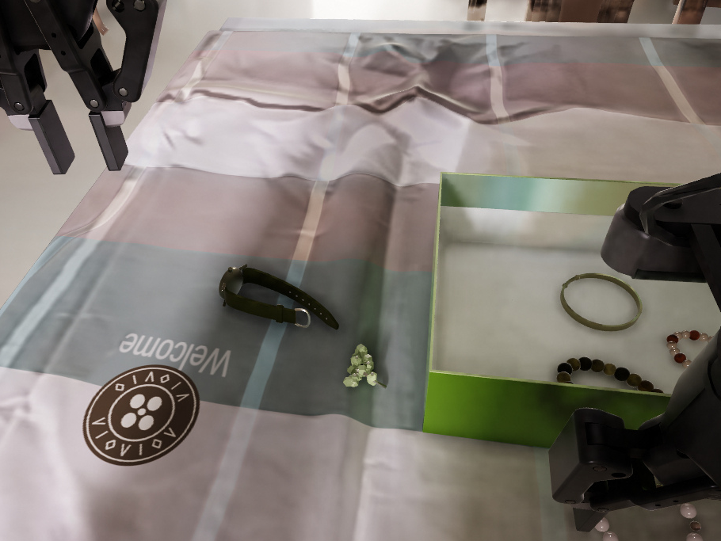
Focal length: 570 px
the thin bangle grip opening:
6.2 centimeters
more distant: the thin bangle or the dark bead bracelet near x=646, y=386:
the thin bangle
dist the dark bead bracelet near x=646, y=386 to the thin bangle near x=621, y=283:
10.4 centimeters
